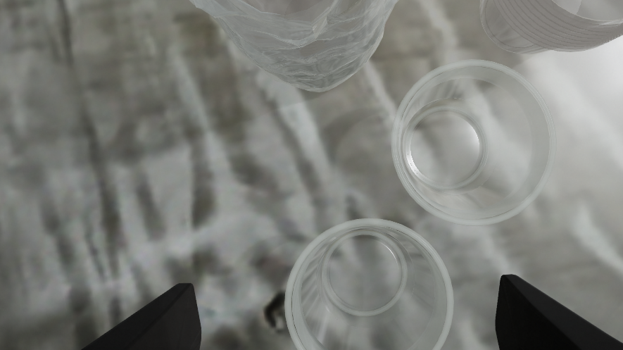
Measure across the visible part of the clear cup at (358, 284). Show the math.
Real size ≈ 4.6 cm
Endpoints: (287, 284), (451, 284)
Size in pixels = 451 − 287 = 164 px
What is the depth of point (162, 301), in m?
0.096
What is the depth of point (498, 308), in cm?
11.0
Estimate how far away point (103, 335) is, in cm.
8.2
